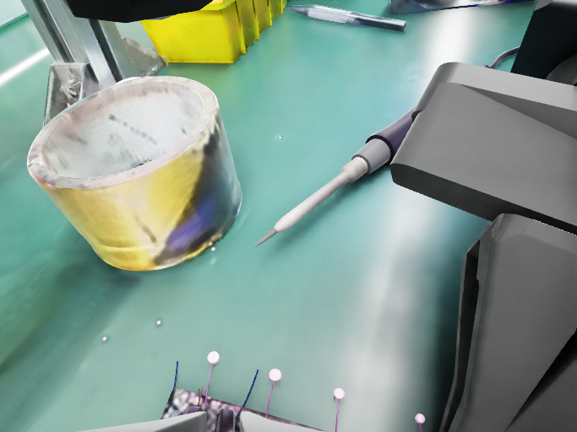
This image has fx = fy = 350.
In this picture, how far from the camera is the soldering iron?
about 18.6 cm
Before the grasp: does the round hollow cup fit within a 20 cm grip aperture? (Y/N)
Y
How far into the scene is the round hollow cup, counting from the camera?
about 13.5 cm
